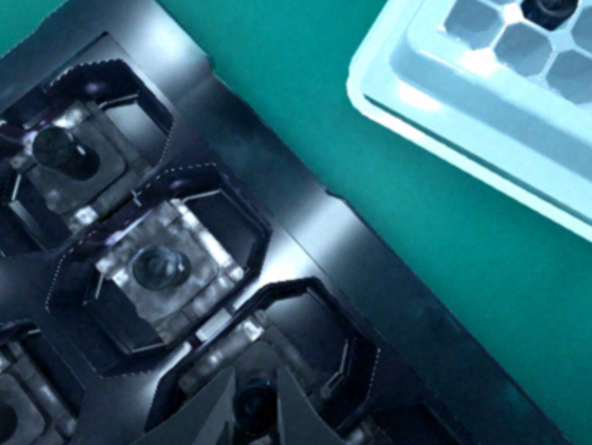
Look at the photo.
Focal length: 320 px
What's the range from the camera to the spot at pixel column 135, row 259?
Estimated at 95 millimetres.
i need the depth for the spot at pixel column 154, row 204
Approximately 120 millimetres.
I need the actual distance from the spot at pixel column 154, row 204 to the spot at pixel column 425, row 341, not the on-screen one.
Best guess: 107 millimetres.
Tell me the distance between the camera and the spot at pixel column 416, row 215.
It's roughly 132 millimetres from the lens.
Work out how far the spot at pixel column 333, row 305 is from the camera's viewpoint.
Around 119 millimetres.
Pick the nearer of the spot at pixel column 37, row 242 and the spot at pixel column 310, row 3.
The spot at pixel column 37, row 242, I think.
Could you check if the spot at pixel column 425, row 341 is closer to the camera than 300 millimetres?
yes
How far are the spot at pixel column 333, row 305 and the spot at pixel column 135, row 259 from each other?
approx 70 millimetres
